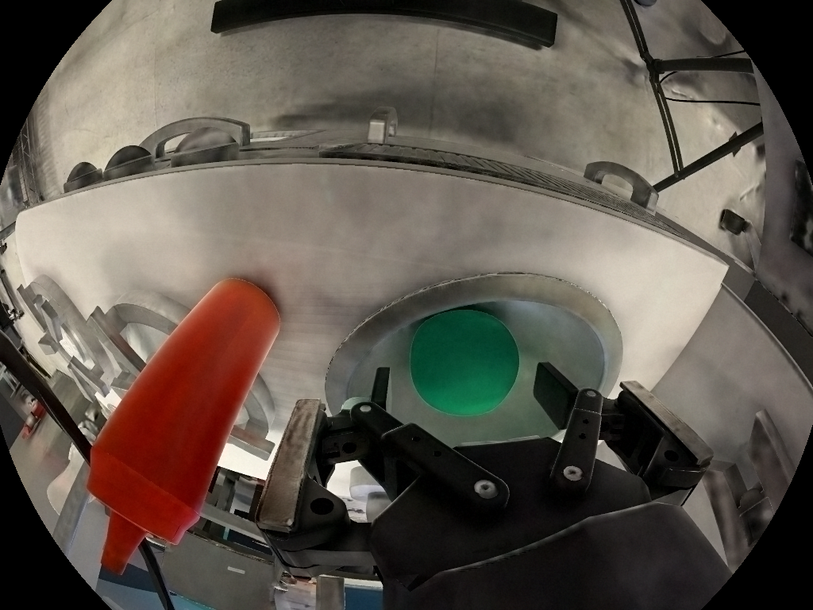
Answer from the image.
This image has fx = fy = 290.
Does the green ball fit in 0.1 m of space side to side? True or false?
True.
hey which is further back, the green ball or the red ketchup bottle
The green ball.
